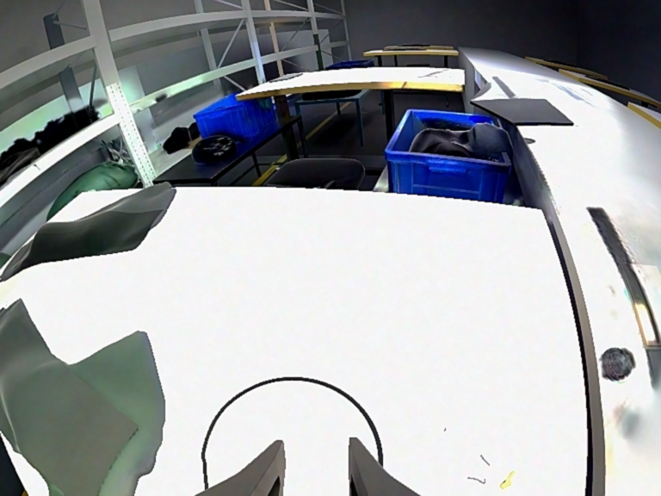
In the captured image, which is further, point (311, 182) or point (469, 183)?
point (311, 182)

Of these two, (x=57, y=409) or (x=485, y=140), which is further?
(x=485, y=140)

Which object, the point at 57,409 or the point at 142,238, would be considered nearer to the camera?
the point at 57,409

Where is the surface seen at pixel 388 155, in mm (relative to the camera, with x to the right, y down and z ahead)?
(156, -249, 756)

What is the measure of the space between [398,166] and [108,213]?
72.5 centimetres

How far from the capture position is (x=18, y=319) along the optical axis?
289 millimetres

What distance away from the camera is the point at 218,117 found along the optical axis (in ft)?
4.803

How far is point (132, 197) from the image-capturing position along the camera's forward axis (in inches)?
21.74

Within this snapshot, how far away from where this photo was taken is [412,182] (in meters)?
0.787

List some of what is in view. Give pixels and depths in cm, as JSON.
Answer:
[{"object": "fabric panel", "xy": [75, 444], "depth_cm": 16.0}, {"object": "dark flat panel", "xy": [550, 114], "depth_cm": 73.1}]

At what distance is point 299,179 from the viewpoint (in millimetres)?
1167

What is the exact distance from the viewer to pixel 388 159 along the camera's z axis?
2.509 feet

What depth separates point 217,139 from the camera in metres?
1.373

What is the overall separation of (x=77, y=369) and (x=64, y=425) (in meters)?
0.067

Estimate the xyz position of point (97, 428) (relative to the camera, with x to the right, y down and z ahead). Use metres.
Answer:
(-0.212, 0.164, 0.173)

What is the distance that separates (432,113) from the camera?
3.496 ft

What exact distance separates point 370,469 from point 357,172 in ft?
3.807

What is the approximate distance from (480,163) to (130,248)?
78.8 cm
